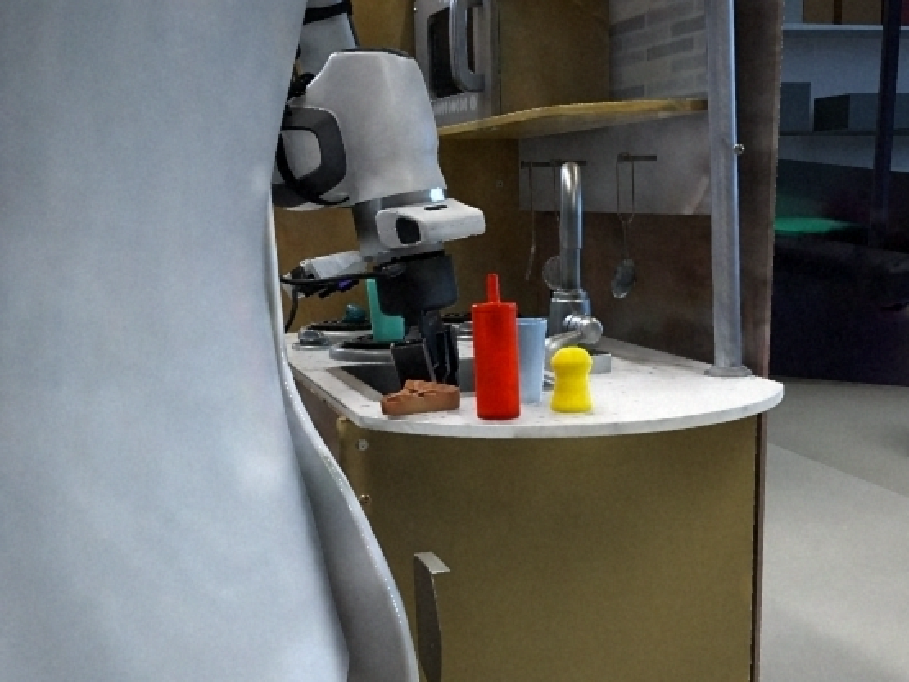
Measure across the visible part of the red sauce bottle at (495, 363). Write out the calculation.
Physical size ≈ 11.0 cm
Edges: (492, 275), (498, 419)
Apparent size = √((498 − 492)² + (419 − 275)²) = 144 px
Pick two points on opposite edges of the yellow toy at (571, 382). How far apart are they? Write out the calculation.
Physical size ≈ 5.1 cm
Edges: (571, 347), (571, 413)
Apparent size = 413 − 347 = 66 px
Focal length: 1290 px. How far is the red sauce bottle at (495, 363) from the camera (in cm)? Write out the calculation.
Distance = focal length × physical size / apparent size = 1290 × 11.0 / 144 = 98.5 cm
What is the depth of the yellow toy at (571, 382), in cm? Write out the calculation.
Distance = focal length × physical size / apparent size = 1290 × 5.1 / 66 = 99.7 cm
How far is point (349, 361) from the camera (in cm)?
136.1
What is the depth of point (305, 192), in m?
1.143
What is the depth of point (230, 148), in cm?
59.8
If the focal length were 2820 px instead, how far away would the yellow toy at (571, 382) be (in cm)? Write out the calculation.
Distance = focal length × physical size / apparent size = 2820 × 5.1 / 66 = 217.9 cm
